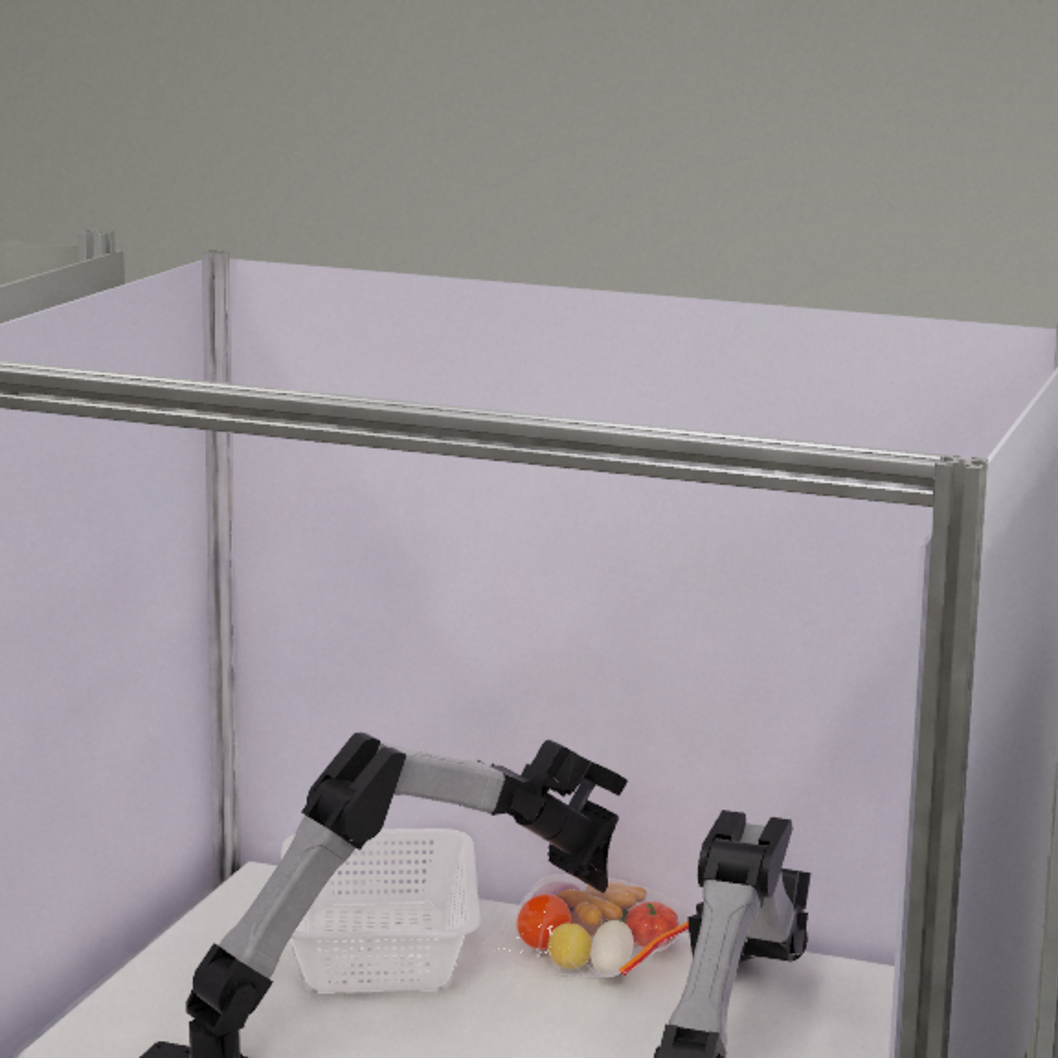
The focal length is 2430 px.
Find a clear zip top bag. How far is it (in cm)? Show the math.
Pixel: (566, 926)
Endpoints: (506, 918), (677, 935)
Size in pixels = √((677 - 506)² + (935 - 918)²) = 172 px
True size ≈ 24.1 cm
Distance = focal length × true size / size in pixels = 2430 × 24.1 / 172 = 340.5 cm
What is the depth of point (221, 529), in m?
3.553
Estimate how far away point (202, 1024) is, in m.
3.020
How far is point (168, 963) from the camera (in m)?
3.366
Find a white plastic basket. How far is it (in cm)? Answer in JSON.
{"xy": [315, 952], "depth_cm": 324.8}
